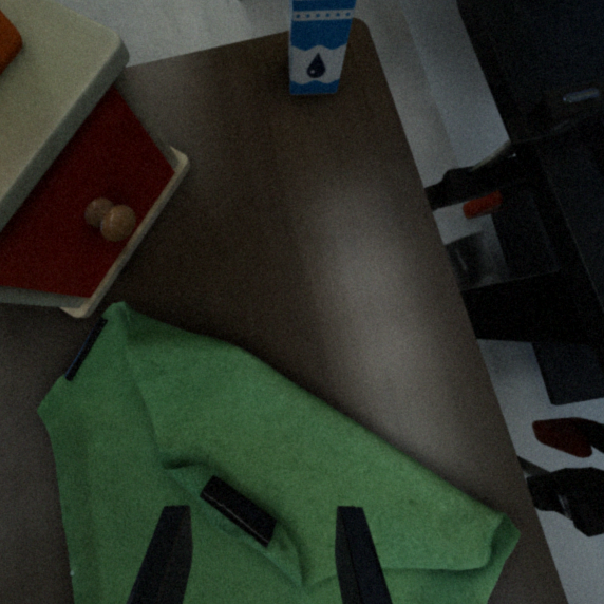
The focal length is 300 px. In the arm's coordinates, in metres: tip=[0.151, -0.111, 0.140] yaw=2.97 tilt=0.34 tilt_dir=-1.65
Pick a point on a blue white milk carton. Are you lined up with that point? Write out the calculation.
Blue white milk carton: pixel (327, 23)
Where the gripper would land: (273, 422)
Offset right in the image ≈ 0.035 m
Offset up in the image ≈ 0.254 m
Image right, in the arm's axes = (cos(yaw), sin(yaw)) = (cos(2.97), sin(2.97)) = (-0.985, 0.171)
Image up, in the arm's axes = (-sin(yaw), cos(yaw)) = (-0.171, -0.985)
Move = offset right × image right + offset up × image up = 0.035 × (-0.985, 0.171) + 0.254 × (-0.171, -0.985) = (-0.078, -0.244) m
Target = tip + move = (0.151, -0.111) + (-0.078, -0.244) = (0.073, -0.355) m
Distance to move = √((-0.078)² + (-0.244)²) = 0.256 m
Lined up (within 0.02 m)? 0.256 ≥ 0.02, so no
